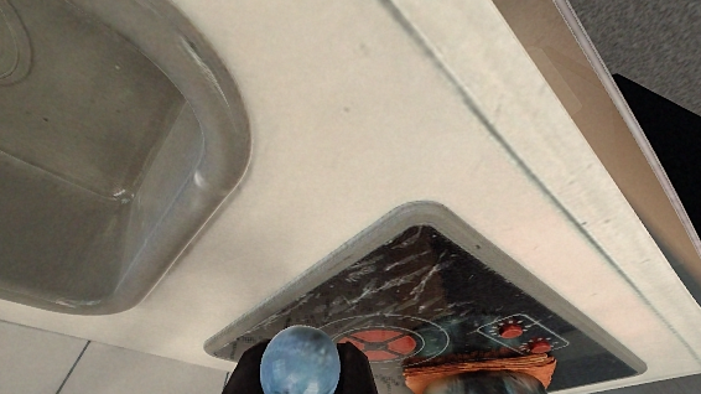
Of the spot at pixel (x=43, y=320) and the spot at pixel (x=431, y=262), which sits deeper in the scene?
spot at pixel (x=43, y=320)

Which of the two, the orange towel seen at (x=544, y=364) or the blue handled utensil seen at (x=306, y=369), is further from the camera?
orange towel

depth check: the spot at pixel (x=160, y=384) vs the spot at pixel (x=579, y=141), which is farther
spot at pixel (x=160, y=384)

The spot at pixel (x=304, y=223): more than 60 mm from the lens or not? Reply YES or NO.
YES

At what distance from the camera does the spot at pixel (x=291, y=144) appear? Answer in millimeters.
87

